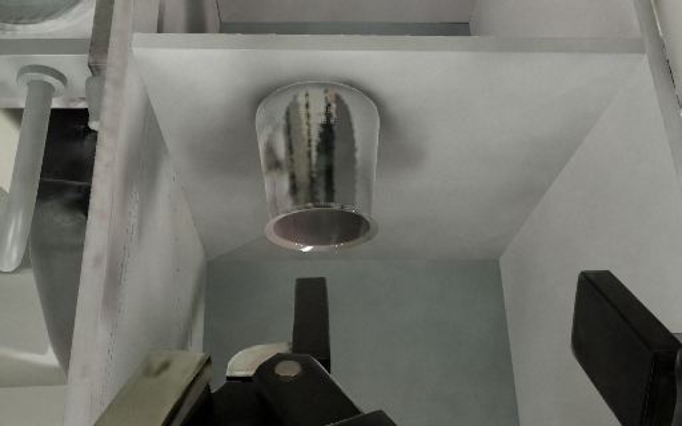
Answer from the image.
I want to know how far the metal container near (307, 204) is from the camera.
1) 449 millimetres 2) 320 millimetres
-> 2
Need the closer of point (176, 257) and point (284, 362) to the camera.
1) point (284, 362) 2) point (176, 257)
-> 1
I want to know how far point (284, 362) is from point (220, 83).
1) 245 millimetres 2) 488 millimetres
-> 1
